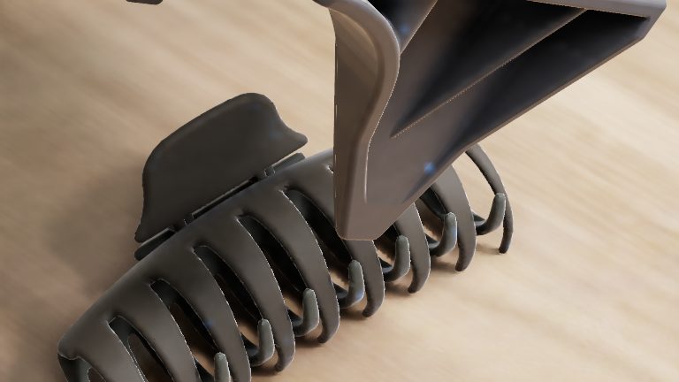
Tell me the distance between the camera and pixel [408, 117].
1. 518 mm
2. 303 mm
-> 1
Tell me the distance between the camera and pixel [482, 210].
1. 639 mm
2. 1251 mm
-> 1
Tell me the distance between the camera and pixel [212, 334].
1. 293 mm
2. 416 mm
3. 207 mm
4. 589 mm
-> 4
Tell me the distance between the camera and pixel [518, 321].
1. 168 mm
2. 88 mm
3. 323 mm
4. 620 mm
-> 4
Tell me the distance between the camera and pixel [81, 92].
1. 662 mm
2. 1293 mm
3. 338 mm
-> 1
Tell me the distance between the camera and pixel [545, 306].
1. 2498 mm
2. 623 mm
3. 5004 mm
4. 1247 mm
-> 2
How far apart are pixel [545, 306] and pixel [81, 92] in real space, point to point?
1. 336 mm
2. 126 mm
3. 206 mm
4. 77 mm
-> 2
